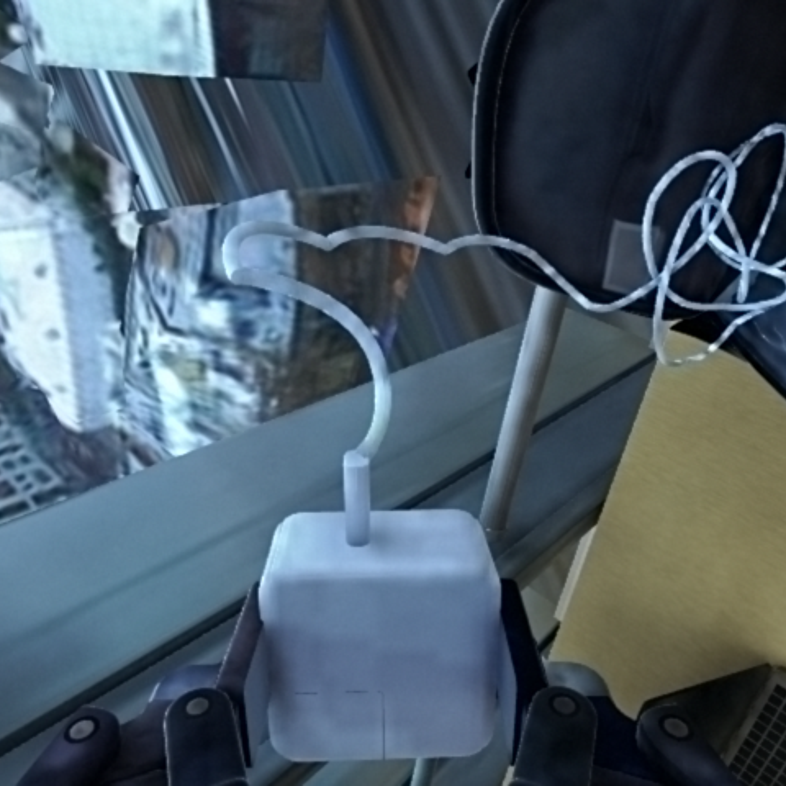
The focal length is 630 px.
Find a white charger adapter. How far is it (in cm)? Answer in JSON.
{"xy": [423, 636], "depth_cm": 14.5}
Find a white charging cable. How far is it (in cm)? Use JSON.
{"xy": [338, 238], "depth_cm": 19.6}
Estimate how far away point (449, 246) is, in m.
0.244
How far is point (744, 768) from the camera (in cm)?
89.8
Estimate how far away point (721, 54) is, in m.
0.470
